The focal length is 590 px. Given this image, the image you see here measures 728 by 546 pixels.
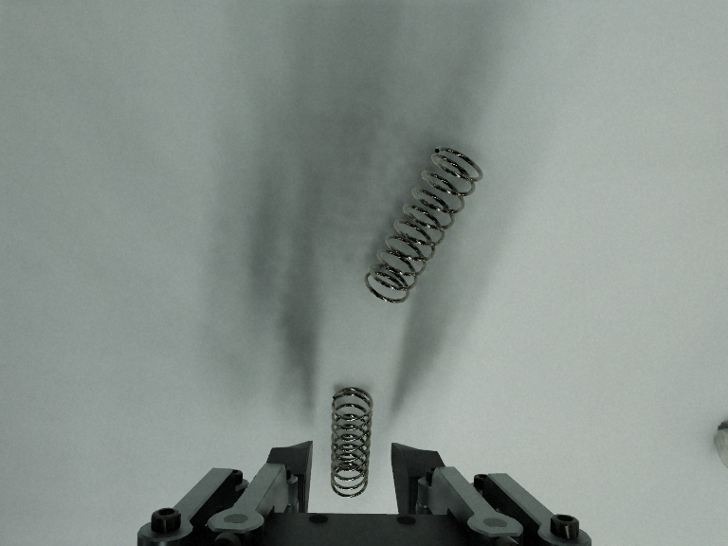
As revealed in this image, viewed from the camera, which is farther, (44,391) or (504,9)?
(44,391)

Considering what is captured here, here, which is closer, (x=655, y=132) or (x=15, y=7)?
(x=15, y=7)

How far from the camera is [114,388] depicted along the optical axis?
0.23 m

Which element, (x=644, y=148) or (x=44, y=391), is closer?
(x=644, y=148)

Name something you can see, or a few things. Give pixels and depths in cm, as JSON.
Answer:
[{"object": "silver coil spring", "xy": [358, 466], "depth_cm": 23.7}]

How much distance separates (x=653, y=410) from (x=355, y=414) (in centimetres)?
12.2

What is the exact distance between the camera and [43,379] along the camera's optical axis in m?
0.23

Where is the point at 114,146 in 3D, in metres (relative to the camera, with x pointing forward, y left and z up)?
(0.174, 0.073, 0.037)

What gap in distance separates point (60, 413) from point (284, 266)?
0.12m

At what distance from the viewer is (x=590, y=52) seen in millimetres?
161

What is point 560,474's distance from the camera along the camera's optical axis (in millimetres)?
266

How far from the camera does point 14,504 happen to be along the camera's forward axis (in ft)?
0.89

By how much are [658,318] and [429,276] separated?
0.283 ft

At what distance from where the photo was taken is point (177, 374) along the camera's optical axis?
22.7 cm

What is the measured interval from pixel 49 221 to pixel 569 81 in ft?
0.53

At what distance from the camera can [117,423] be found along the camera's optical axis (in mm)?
242

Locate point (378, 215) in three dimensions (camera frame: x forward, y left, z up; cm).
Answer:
(18.9, -0.5, 1.8)

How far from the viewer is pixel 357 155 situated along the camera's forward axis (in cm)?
17.7
